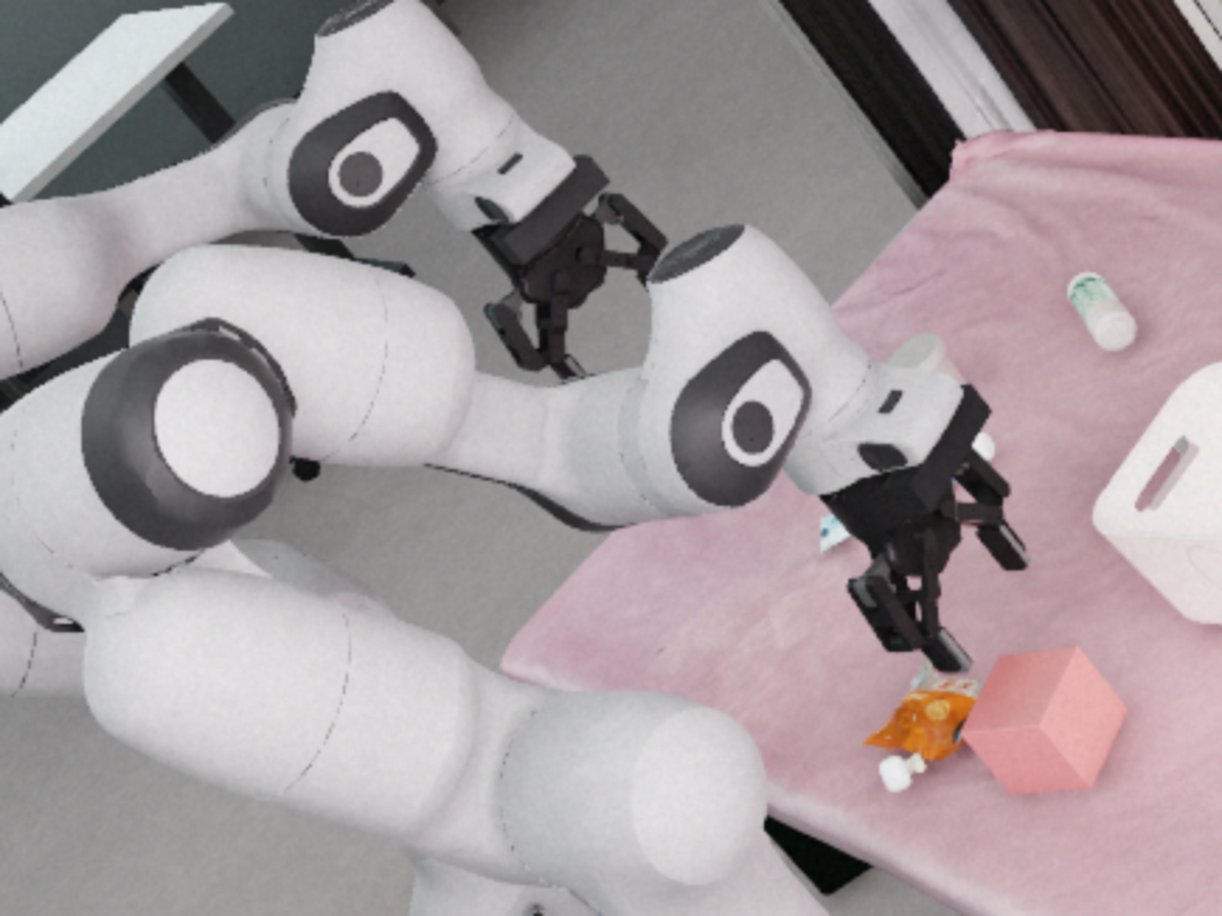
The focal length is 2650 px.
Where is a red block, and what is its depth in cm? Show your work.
Pixel: (1054, 729)
Edges: (1010, 791), (1081, 649)
Size in pixels = √((1081 − 1010)² + (791 − 649)²) = 159 px
Real size ≈ 11.4 cm
Depth = focal length × real size / size in pixels = 2650 × 11.4 / 159 = 190.0 cm
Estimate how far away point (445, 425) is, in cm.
143.8
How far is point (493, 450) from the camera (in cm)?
159.0
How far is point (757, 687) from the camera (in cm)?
216.4
